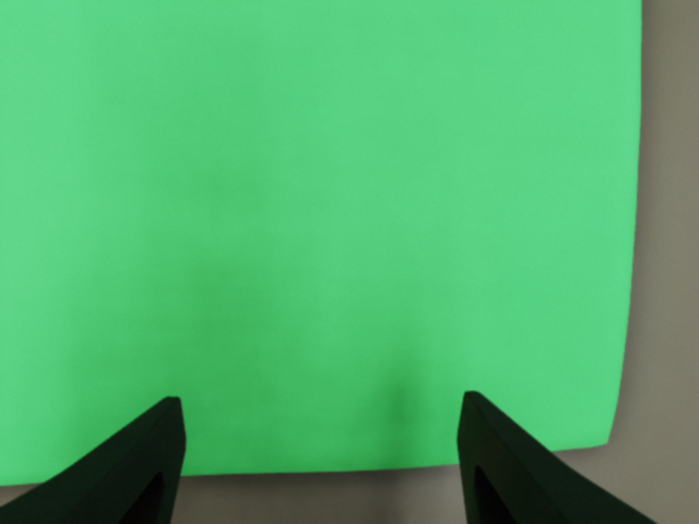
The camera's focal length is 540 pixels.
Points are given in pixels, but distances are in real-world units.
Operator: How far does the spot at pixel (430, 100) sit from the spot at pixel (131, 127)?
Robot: approximately 8.8cm
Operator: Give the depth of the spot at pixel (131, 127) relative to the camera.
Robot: approximately 15.9cm
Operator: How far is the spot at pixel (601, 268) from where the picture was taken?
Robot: approximately 15.7cm
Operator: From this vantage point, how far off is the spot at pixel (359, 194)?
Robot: approximately 15.8cm
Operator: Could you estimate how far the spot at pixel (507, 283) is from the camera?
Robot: approximately 15.7cm
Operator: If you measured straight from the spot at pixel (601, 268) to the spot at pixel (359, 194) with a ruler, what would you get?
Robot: approximately 7.3cm
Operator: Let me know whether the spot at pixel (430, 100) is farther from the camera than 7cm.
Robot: yes
